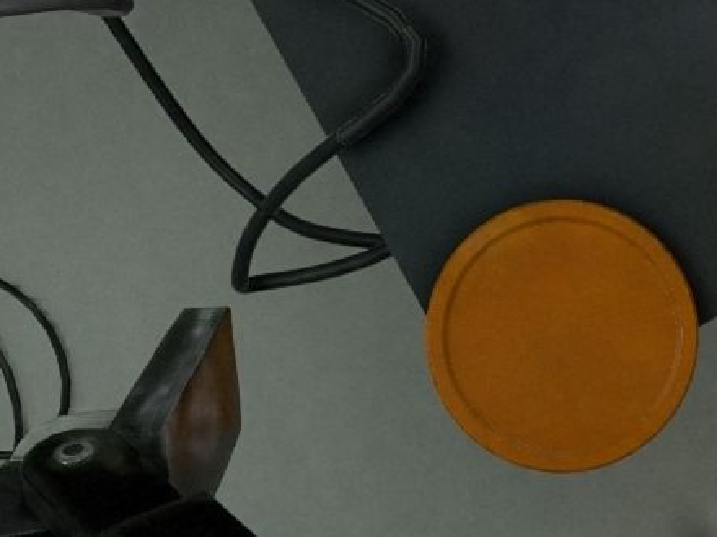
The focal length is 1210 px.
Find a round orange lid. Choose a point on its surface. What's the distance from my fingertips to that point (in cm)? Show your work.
Where the fingertips would meet: pixel (520, 328), depth ≈ 19.4 cm
Round orange lid: pixel (590, 296), depth ≈ 30.3 cm
Ahead = object depth − fingertip depth = 30.3 − 19.4 = 10.9 cm
Right of the fingertips ≈ 1.8 cm
Down from the fingertips ≈ 0.1 cm
Total distance = √(ahead² + right² + down²) = √(10.9² + 1.8² + 0.1²) = 11.0 cm
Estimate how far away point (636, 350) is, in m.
0.30
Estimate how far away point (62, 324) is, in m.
1.17
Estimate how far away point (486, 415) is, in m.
0.30
